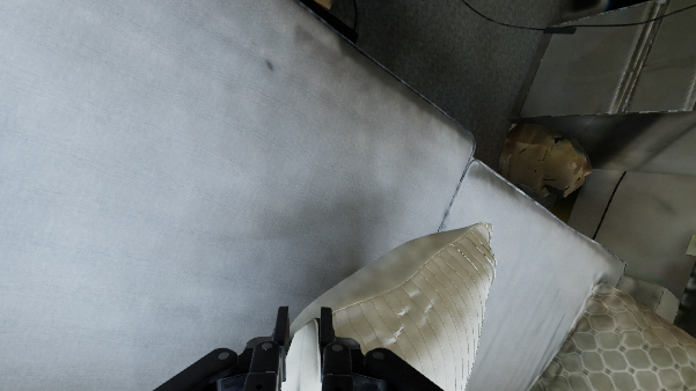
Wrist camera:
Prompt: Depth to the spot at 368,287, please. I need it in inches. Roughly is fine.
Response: about 10 in

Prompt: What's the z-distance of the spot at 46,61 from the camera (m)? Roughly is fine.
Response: about 0.24 m

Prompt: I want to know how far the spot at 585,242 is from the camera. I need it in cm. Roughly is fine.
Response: about 87 cm

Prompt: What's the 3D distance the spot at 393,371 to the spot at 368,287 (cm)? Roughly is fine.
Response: about 12 cm

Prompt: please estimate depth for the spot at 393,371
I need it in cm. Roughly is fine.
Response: about 13 cm

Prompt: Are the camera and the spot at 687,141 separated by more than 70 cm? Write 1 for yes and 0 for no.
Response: 1

